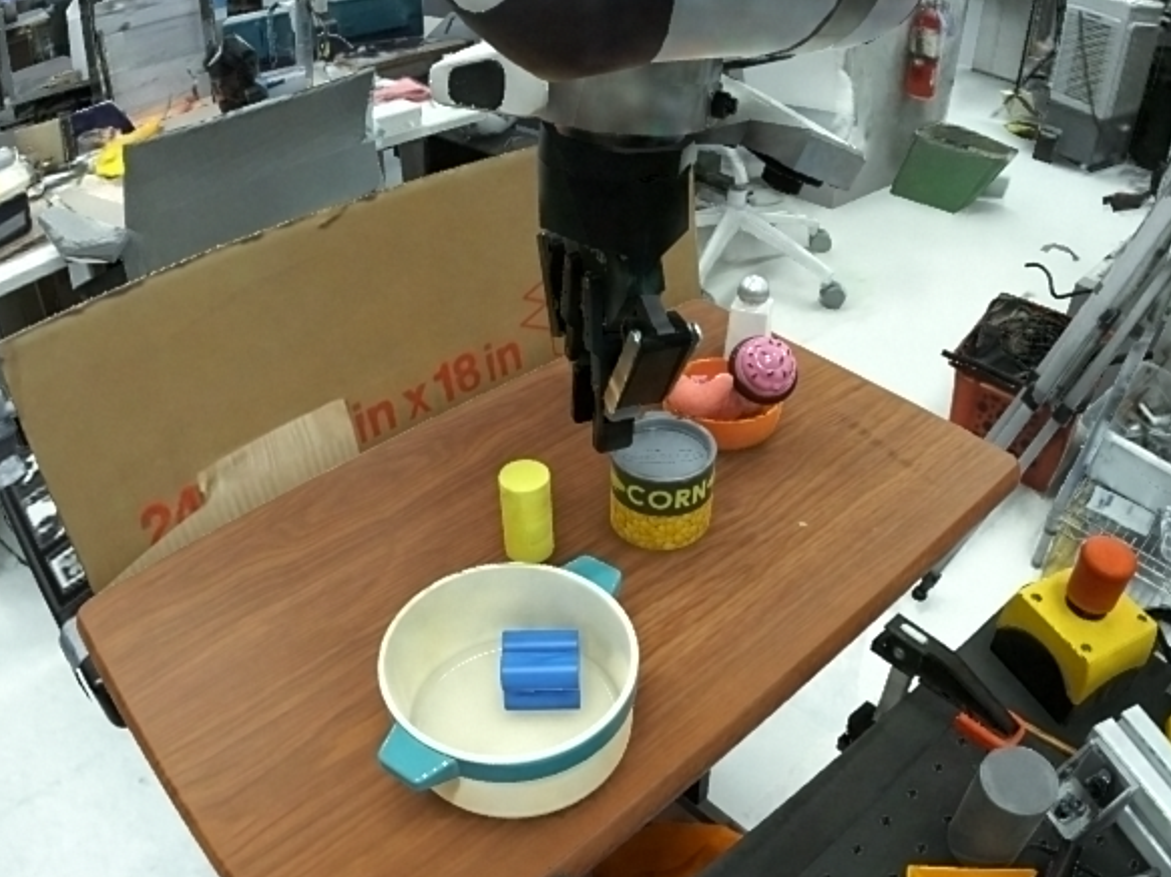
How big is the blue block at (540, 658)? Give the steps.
Physical size ≈ 4.1 cm
Opposite edges: (540, 630), (540, 710)
Size in pixels = 710 − 630 = 80 px
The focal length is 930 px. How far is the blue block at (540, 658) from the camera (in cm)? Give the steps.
Depth = focal length × physical size / size in pixels = 930 × 4.1 / 80 = 47.7 cm
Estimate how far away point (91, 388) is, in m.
0.484
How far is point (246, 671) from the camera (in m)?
0.474
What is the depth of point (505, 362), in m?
0.740
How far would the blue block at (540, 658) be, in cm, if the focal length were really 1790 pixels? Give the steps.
Depth = focal length × physical size / size in pixels = 1790 × 4.1 / 80 = 91.7 cm
